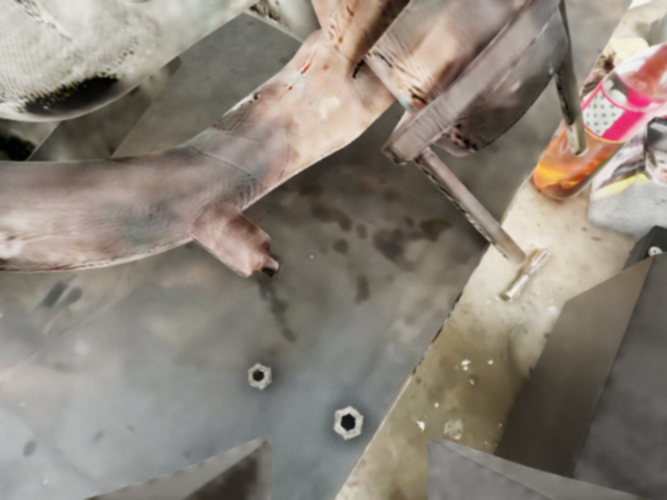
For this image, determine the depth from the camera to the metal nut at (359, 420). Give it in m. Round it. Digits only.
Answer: 0.14
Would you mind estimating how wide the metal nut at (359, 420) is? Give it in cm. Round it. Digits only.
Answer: 1
